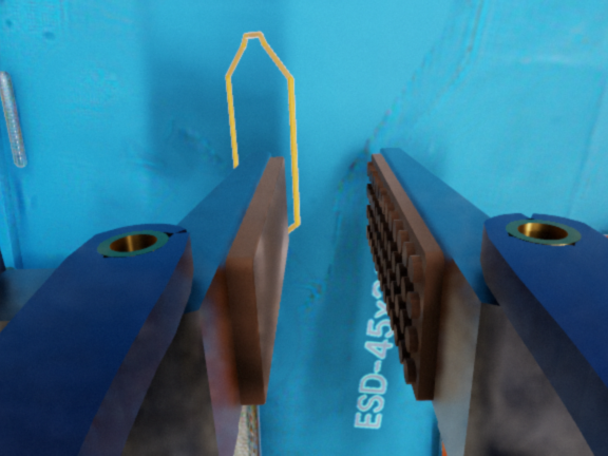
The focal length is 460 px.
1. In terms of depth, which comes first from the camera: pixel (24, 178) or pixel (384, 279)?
pixel (384, 279)
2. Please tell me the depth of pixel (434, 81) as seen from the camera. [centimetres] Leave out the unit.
12.0
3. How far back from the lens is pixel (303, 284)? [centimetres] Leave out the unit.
14.2
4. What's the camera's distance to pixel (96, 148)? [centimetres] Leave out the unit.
12.8
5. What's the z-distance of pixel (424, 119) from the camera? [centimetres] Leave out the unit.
12.3
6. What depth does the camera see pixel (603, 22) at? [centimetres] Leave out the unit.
11.4
